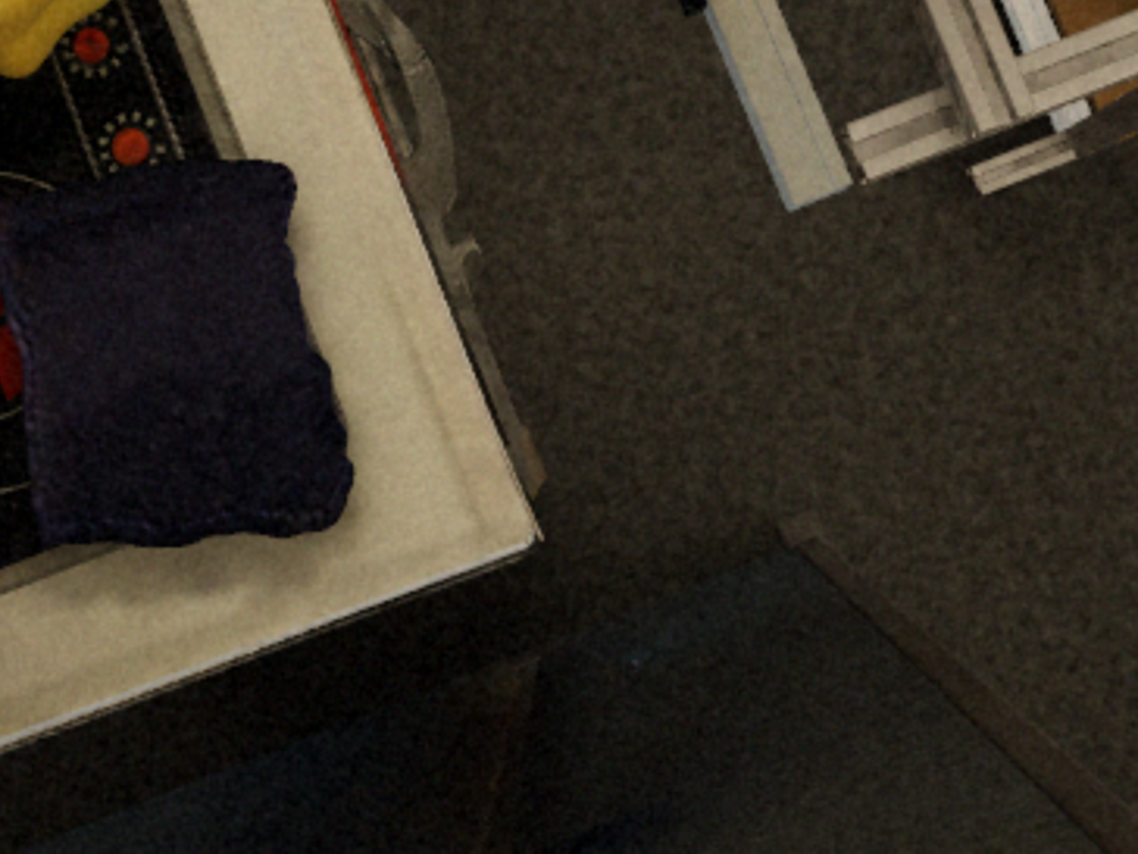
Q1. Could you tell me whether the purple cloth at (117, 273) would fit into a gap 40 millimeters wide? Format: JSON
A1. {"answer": false}

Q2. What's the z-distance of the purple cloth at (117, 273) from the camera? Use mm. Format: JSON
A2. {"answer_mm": 635}

